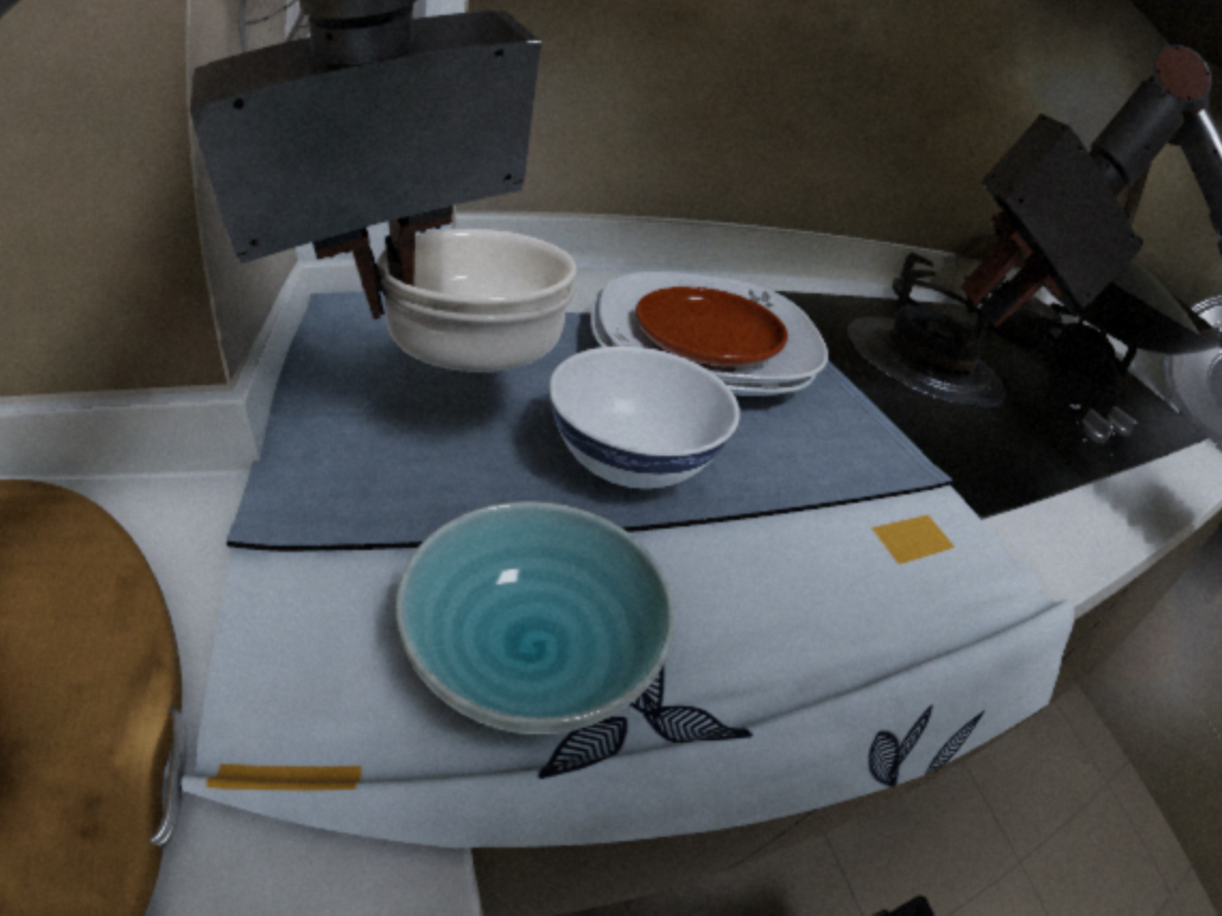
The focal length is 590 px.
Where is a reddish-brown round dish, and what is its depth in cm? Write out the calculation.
Pixel: (677, 317)
Edge pixels: (635, 311), (787, 341)
Apparent span = √((787 − 635)² + (341 − 311)²) = 155 px
Real span ≈ 13.6 cm
Distance = focal length × real span ÷ apparent span = 590 × 13.6 ÷ 155 = 51.8 cm
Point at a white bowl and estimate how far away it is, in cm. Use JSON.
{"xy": [602, 411], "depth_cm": 40.9}
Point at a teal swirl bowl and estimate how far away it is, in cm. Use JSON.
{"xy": [581, 615], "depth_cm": 27.4}
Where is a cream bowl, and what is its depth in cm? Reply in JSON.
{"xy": [514, 264], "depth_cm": 39.0}
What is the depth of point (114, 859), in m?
0.12
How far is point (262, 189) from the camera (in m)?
0.21
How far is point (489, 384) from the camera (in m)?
0.46
